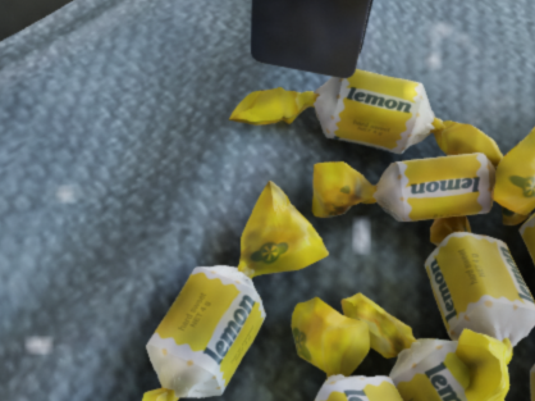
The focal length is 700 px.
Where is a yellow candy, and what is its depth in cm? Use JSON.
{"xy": [385, 113], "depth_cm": 14.9}
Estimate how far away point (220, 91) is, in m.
0.17
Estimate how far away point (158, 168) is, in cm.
15.6
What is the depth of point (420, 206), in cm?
14.0
